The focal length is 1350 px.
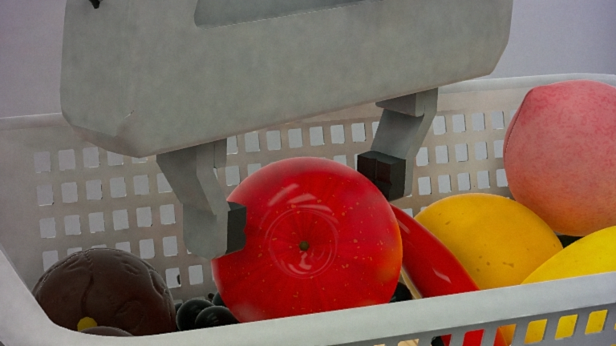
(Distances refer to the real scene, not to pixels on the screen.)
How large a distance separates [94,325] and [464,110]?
22.1cm

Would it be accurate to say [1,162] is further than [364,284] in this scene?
Yes

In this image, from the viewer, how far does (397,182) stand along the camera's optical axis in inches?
20.96

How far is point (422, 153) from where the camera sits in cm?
84.3

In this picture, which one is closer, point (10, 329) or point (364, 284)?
point (10, 329)

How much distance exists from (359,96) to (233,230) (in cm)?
6.9

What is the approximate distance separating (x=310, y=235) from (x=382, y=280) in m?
0.034

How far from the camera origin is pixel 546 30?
2.891ft

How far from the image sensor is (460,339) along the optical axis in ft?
1.243

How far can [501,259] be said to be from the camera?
22.66 inches

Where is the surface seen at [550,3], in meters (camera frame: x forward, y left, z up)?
(0.878, -0.158, 0.111)

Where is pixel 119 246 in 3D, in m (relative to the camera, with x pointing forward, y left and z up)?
(0.732, 0.102, -0.040)

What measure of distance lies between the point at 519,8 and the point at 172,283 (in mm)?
290

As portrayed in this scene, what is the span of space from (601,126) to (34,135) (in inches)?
9.49

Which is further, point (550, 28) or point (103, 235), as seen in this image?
point (550, 28)

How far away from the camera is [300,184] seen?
1.612ft

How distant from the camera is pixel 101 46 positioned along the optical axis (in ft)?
1.361

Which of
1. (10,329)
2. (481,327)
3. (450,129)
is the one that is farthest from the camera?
(450,129)

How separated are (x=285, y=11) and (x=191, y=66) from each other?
0.151 ft

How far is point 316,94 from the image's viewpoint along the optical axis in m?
0.471

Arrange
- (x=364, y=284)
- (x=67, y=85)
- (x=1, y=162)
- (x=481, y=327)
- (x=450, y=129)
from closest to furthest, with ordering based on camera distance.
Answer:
(x=481, y=327)
(x=67, y=85)
(x=364, y=284)
(x=1, y=162)
(x=450, y=129)

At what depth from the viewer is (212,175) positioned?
0.455 metres

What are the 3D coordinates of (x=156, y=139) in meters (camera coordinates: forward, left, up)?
(0.423, 0.047, 0.010)
